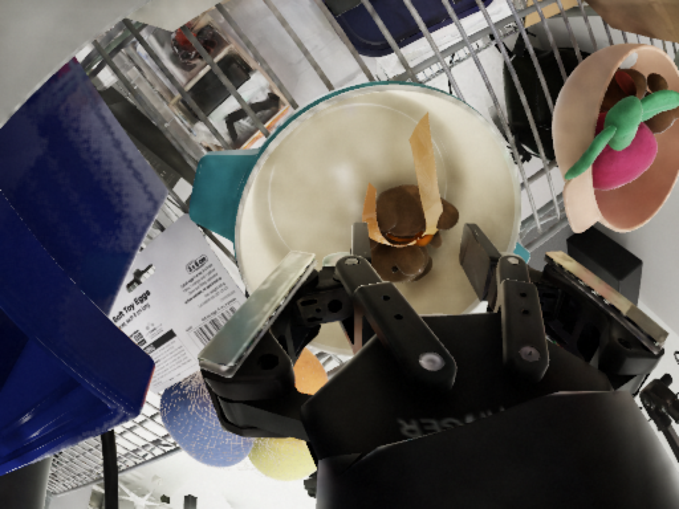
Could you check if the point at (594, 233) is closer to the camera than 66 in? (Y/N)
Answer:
Y.
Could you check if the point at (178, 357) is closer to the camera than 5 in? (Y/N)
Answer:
N.
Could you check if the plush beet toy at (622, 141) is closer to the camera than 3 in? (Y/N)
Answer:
N.
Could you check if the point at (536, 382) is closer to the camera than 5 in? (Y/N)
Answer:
Y.
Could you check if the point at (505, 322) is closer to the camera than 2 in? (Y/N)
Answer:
N.
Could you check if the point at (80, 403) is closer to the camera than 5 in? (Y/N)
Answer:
Y.
